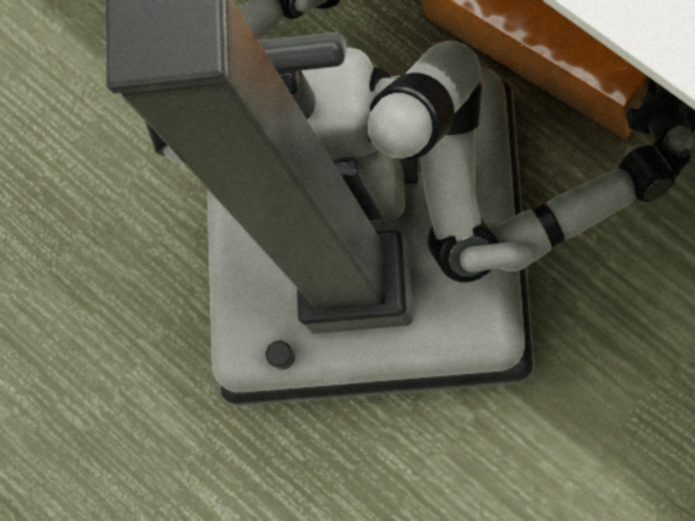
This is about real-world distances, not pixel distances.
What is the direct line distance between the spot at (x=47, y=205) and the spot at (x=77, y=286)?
Close to 0.15 m.
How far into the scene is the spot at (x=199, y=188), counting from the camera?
Roughly 2.76 m from the viewpoint.
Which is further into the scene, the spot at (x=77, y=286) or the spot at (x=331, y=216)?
The farther one is the spot at (x=77, y=286).
